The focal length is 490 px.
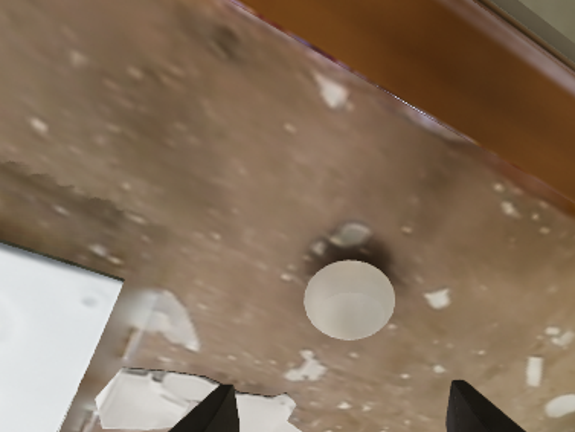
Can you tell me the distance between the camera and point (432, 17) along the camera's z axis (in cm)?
10.0

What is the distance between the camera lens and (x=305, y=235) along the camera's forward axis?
0.133m

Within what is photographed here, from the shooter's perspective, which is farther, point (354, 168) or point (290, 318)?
point (290, 318)

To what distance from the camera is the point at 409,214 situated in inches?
4.98

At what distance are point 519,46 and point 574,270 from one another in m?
0.069

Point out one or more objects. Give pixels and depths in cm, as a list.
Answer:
- big flake [136, 400]: 17.8 cm

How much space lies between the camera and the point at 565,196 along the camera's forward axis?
119 millimetres

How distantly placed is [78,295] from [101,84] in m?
0.049

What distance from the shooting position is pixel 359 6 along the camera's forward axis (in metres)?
0.101

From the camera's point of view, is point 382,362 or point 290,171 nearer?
point 290,171

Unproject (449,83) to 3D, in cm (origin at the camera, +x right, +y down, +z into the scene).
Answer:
(3.5, -2.8, 10.7)

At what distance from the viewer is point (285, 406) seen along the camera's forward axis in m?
0.176

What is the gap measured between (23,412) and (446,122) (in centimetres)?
14.5

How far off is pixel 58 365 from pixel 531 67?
0.140 meters

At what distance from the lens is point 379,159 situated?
11.9 cm

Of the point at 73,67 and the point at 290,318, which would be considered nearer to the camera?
the point at 73,67

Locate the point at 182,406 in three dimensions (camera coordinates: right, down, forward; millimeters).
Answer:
(-37, 70, 179)

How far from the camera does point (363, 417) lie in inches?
7.15
